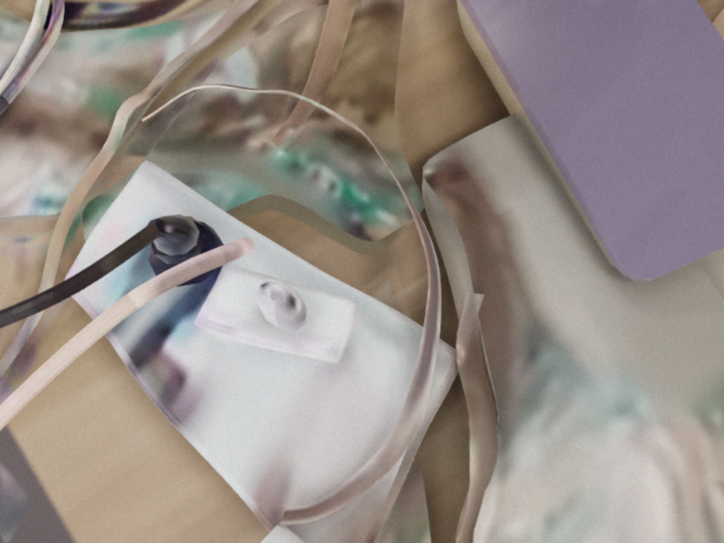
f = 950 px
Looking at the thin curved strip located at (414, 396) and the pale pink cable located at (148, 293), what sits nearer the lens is the pale pink cable.
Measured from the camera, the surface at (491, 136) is 348 millimeters away.
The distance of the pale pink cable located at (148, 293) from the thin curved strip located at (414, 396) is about 117 millimeters.
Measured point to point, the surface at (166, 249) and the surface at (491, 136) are 127 millimeters apart.
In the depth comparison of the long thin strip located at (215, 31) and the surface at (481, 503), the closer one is the surface at (481, 503).
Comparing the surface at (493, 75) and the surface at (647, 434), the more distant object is the surface at (493, 75).
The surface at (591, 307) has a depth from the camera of 316 millimeters.
